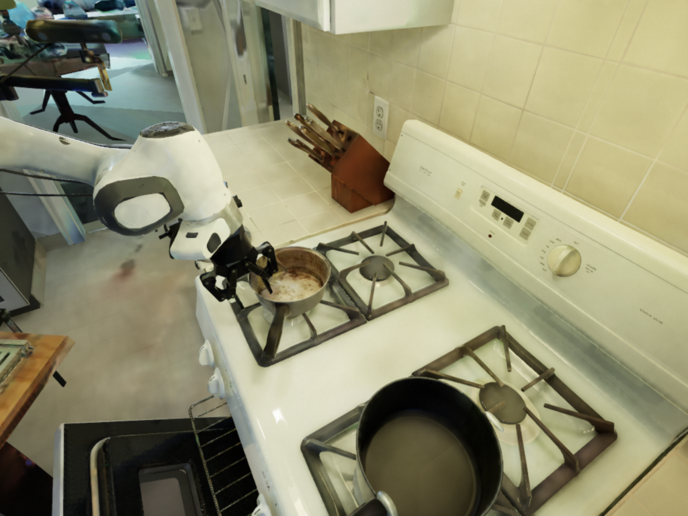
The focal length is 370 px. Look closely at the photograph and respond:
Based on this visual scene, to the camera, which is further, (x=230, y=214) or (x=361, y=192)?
(x=361, y=192)

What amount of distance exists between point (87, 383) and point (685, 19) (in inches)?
84.51

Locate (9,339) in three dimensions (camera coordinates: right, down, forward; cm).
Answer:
(-81.9, 20.0, 91.4)

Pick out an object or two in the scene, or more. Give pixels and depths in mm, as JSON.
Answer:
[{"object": "black pot", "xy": [398, 456], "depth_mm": 538}, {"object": "burner grate", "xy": [310, 454], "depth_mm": 563}]

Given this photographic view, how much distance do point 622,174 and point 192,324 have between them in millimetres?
1844

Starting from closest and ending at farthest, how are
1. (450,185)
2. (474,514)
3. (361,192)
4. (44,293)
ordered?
(474,514)
(450,185)
(361,192)
(44,293)

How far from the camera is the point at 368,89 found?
1.151m

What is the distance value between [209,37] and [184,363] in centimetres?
177.7

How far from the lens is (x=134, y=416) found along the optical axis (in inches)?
60.74

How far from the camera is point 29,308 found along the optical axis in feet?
6.384

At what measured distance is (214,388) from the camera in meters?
0.724

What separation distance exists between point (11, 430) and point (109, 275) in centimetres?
152.7

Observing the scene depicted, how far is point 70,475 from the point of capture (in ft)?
2.686

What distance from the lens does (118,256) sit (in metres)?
2.301

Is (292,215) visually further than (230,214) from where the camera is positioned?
Yes

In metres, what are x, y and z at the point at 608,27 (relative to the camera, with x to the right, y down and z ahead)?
(0.399, -0.348, 0.564)

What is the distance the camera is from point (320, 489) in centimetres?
52.8

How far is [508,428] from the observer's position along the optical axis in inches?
24.10
